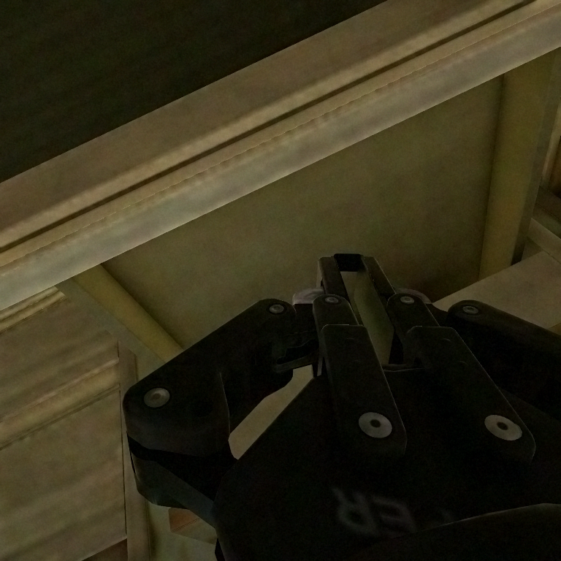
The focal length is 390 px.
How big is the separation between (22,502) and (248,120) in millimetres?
389

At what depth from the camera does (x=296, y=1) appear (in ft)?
2.269

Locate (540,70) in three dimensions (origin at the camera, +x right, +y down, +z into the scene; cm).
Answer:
(16.5, -13.3, 24.8)

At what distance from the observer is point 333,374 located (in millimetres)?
86

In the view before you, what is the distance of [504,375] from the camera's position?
0.122m

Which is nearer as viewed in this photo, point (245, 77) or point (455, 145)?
point (245, 77)

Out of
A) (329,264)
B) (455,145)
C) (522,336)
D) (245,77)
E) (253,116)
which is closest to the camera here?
(522,336)

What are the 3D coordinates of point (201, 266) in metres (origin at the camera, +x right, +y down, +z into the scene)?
(-0.062, -0.011, 0.308)

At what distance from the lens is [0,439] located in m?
0.430

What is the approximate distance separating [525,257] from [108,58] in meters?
0.694

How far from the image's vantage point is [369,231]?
0.341m

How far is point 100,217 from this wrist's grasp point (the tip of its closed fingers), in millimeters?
137

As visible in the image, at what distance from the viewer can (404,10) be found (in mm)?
232

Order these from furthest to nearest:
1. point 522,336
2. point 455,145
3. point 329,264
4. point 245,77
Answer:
point 455,145
point 245,77
point 329,264
point 522,336

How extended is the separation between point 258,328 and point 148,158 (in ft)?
0.465

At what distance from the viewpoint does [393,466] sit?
69mm

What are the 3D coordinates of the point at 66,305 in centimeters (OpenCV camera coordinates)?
(-27.9, 3.3, 51.2)

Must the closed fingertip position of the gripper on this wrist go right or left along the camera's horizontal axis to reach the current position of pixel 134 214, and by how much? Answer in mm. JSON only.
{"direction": "left", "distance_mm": 97}

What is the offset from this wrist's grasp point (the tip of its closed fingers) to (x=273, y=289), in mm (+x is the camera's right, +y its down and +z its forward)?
(-34, 9, 181)

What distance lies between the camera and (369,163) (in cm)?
29.3

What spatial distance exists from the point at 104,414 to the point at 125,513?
0.325 feet

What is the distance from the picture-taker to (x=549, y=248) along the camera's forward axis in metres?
0.351

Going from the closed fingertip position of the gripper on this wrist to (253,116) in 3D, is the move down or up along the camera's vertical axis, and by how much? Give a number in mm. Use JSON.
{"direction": "up", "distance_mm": 86}

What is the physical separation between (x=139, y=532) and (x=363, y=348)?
0.304 metres

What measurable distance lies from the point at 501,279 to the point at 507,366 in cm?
26.2

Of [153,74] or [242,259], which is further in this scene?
[153,74]

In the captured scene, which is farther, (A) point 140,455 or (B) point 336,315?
(B) point 336,315
